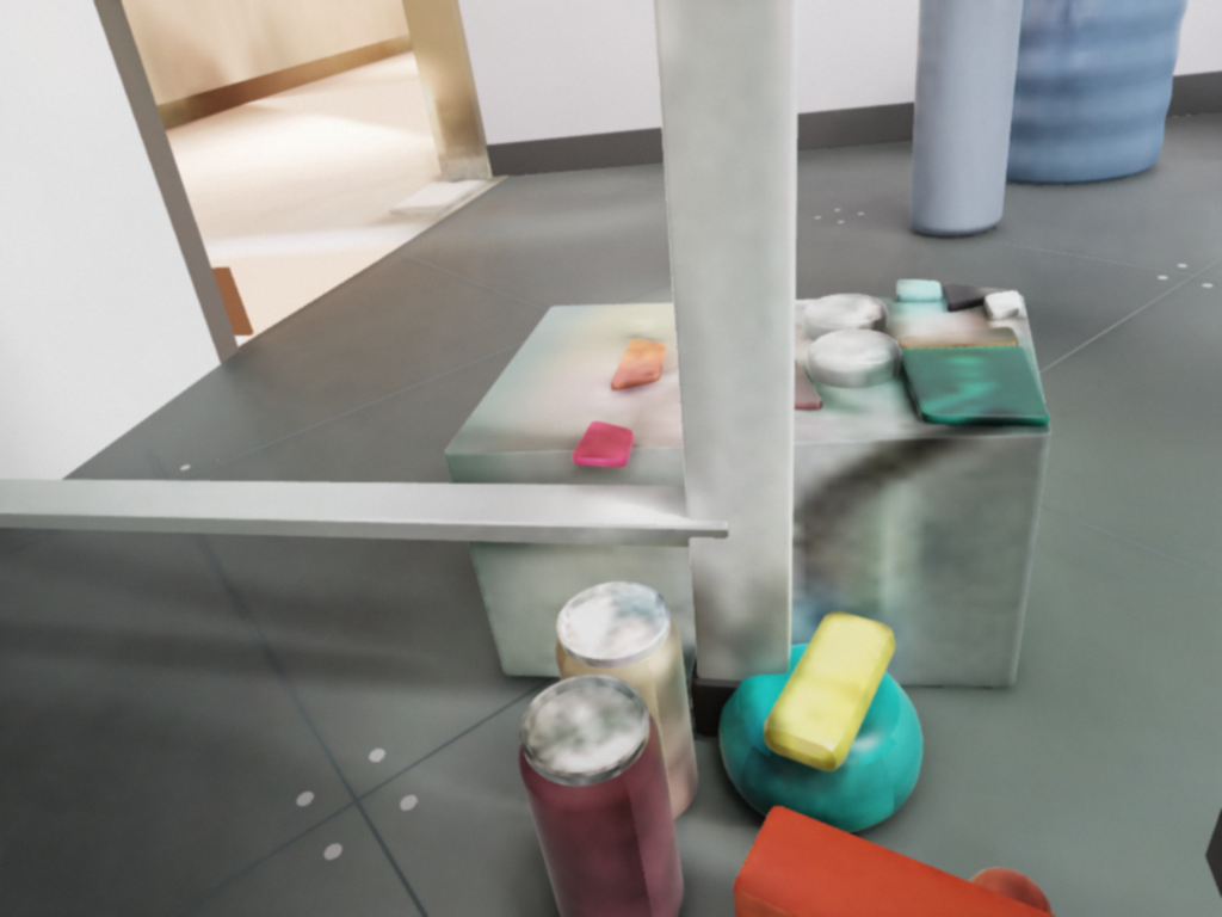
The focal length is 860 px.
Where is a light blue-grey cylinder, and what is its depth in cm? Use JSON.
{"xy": [973, 54], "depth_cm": 103.7}
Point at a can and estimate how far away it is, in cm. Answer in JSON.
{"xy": [594, 727], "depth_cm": 36.0}
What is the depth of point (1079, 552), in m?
0.59
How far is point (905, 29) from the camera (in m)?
1.58
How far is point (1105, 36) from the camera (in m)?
1.18
